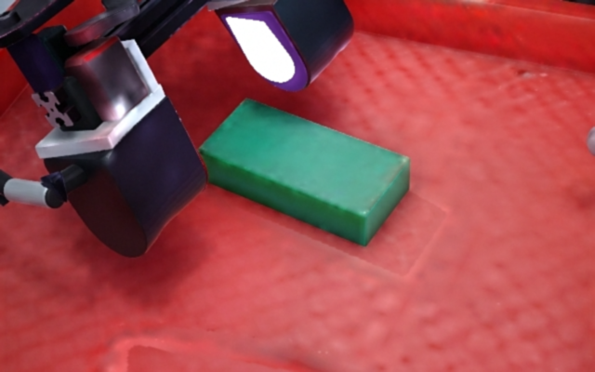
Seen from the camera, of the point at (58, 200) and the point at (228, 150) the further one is the point at (228, 150).
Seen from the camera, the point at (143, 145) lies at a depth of thirty centimetres.
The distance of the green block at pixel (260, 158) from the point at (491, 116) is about eight centimetres.
